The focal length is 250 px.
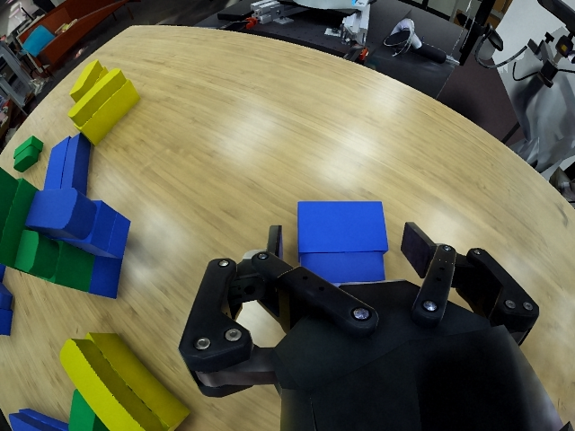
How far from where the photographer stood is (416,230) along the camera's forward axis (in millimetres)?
143

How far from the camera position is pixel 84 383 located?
10.0 centimetres

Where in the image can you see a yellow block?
[104,365]

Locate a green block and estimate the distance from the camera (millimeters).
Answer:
(46, 256), 108 millimeters

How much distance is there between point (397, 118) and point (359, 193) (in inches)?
4.59

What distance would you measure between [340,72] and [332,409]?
1.132ft

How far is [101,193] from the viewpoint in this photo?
0.746 ft

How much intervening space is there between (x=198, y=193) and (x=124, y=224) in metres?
0.08

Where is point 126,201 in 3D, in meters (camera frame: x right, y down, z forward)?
(-0.168, -0.014, 0.221)

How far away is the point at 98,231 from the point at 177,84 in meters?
0.26

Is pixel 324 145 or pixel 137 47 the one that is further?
pixel 137 47

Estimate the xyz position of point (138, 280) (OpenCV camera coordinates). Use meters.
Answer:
(-0.132, 0.058, 0.188)

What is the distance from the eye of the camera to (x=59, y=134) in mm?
284

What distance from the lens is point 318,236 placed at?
0.17 metres

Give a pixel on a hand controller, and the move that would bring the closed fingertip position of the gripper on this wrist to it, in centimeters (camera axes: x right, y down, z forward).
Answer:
(432, 54), offset (25.6, -33.8, 19.8)

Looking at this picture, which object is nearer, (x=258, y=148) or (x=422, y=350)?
(x=422, y=350)

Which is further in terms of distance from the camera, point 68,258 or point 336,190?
point 336,190

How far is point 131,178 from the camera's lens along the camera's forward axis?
23.2 centimetres

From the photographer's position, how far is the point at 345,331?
71mm

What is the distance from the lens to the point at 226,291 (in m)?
0.10
